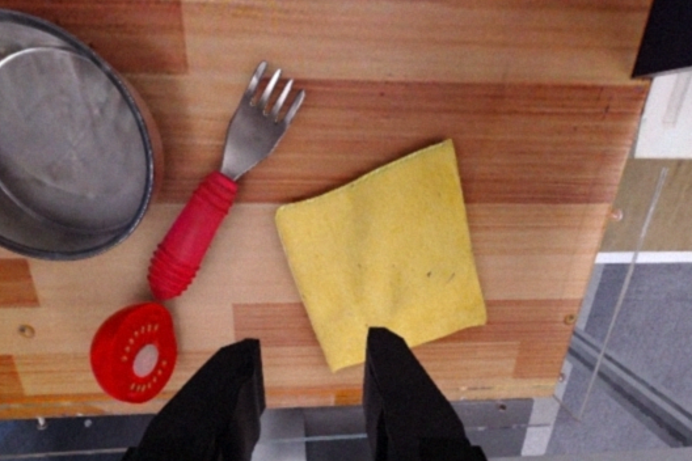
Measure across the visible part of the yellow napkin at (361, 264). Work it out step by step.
Actual size ≈ 10.3 cm
Edge pixels: (296, 286), (469, 230)
Size in pixels = sqrt((469 - 296)^2 + (286 - 230)^2) = 182 px
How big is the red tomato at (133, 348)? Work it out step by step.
Actual size ≈ 5.3 cm
Edge pixels: (133, 303), (133, 403)
Size in pixels = 403 - 303 = 100 px
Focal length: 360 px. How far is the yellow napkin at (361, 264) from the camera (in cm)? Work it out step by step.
Distance = focal length * actual size / size in pixels = 360 * 10.3 / 182 = 20.4 cm
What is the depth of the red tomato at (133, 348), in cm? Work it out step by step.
Distance = focal length * actual size / size in pixels = 360 * 5.3 / 100 = 19.1 cm
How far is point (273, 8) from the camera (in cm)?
16.3
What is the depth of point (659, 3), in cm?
16.9
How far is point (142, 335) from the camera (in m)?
0.19
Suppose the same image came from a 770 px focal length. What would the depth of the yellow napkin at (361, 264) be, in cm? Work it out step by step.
Distance = focal length * actual size / size in pixels = 770 * 10.3 / 182 = 43.6 cm
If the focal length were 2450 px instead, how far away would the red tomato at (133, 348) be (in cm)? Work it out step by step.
Distance = focal length * actual size / size in pixels = 2450 * 5.3 / 100 = 129.8 cm
